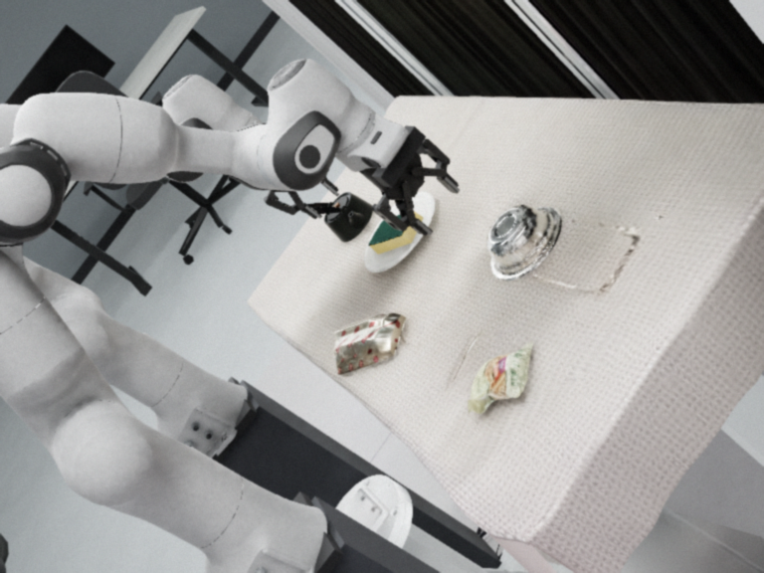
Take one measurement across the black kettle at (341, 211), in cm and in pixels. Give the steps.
Physical size ≈ 8.2 cm
Edge pixels: (327, 224), (358, 197)
Size in pixels = √((358 - 327)² + (224 - 197)²) = 41 px
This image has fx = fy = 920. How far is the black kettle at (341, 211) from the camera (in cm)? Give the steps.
Distance = focal length · physical size / size in pixels = 920 · 8.2 / 41 = 184.0 cm
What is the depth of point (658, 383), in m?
1.030
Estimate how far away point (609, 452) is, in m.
1.023
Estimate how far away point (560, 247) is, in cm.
128.2
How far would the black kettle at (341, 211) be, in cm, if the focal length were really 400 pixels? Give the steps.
Distance = focal length · physical size / size in pixels = 400 · 8.2 / 41 = 80.0 cm
